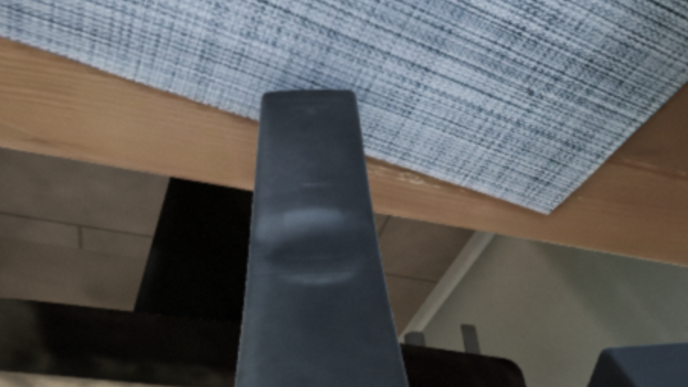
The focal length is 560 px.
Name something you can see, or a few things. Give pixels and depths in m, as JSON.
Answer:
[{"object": "dark grey bar", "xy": [351, 340], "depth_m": 0.158}]

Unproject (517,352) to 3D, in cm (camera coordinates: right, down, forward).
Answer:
(34.4, 31.5, 111.9)

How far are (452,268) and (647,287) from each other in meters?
0.646

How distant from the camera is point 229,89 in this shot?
0.288 meters

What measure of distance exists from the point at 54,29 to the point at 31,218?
1.196m

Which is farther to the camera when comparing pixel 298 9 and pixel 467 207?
pixel 467 207

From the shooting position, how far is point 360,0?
256 millimetres

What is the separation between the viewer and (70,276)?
1468mm

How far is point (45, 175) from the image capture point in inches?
47.17

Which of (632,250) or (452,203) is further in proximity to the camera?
(632,250)

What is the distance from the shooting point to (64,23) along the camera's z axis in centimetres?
26.0

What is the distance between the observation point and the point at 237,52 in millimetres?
272

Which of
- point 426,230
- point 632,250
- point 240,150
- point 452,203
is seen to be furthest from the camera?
point 426,230

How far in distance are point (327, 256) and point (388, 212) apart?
18.0 cm

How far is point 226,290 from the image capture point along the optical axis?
467 mm

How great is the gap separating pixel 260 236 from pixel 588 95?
19.9 centimetres

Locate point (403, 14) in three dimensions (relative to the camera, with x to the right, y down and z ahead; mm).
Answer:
(28, -83, 261)

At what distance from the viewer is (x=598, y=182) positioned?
13.63 inches
